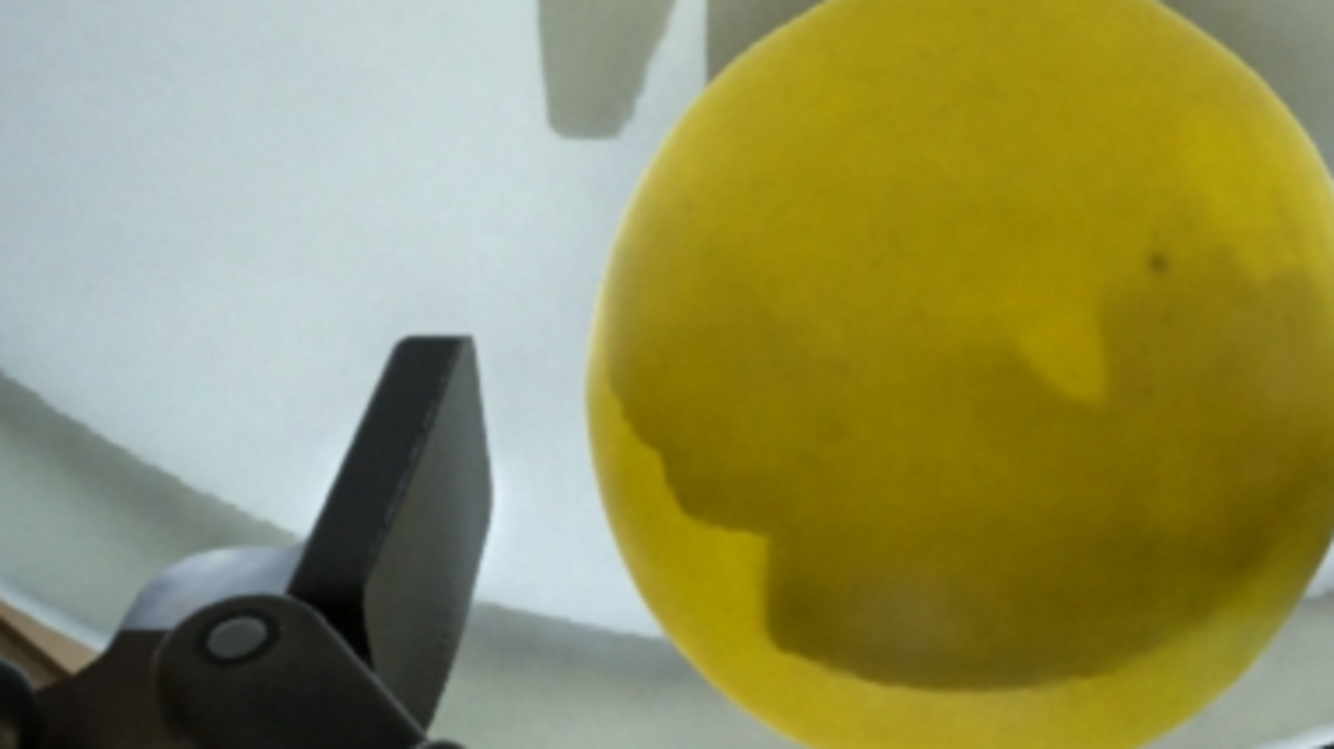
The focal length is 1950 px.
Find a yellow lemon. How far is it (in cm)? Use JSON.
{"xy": [873, 358], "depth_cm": 14.3}
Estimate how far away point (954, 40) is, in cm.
15.6
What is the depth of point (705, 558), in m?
0.15
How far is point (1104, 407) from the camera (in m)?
0.14
